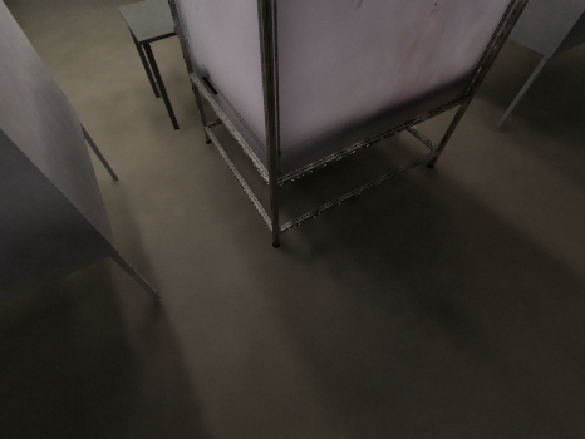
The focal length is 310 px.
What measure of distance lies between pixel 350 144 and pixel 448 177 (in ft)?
3.42

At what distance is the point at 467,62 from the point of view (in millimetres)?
1578

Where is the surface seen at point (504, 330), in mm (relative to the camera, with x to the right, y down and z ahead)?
(1061, 562, 1648)

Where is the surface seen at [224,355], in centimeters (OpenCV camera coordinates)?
(-35.4, 68.4, 152.6)

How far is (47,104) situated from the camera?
116.8cm

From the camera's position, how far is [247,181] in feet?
7.12

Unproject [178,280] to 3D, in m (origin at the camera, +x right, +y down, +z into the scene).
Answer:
(-0.672, 0.353, 1.739)

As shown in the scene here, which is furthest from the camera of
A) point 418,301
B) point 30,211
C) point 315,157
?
point 418,301

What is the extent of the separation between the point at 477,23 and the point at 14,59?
6.143ft

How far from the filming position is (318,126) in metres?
1.31

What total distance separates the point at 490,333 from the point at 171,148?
2376mm

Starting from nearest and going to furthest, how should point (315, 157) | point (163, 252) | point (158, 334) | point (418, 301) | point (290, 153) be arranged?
point (290, 153) < point (315, 157) < point (158, 334) < point (418, 301) < point (163, 252)

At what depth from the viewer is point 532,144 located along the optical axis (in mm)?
2424

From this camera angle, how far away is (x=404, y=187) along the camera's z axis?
2167 mm

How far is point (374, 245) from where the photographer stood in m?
1.91

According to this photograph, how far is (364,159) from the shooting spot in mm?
2309

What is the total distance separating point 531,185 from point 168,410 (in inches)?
101.87

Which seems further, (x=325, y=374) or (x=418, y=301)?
(x=418, y=301)

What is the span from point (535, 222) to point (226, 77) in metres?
2.04

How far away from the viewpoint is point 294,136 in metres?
1.28

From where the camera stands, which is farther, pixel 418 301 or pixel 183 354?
pixel 418 301

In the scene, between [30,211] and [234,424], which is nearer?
[30,211]

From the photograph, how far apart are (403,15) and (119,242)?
1.89 meters
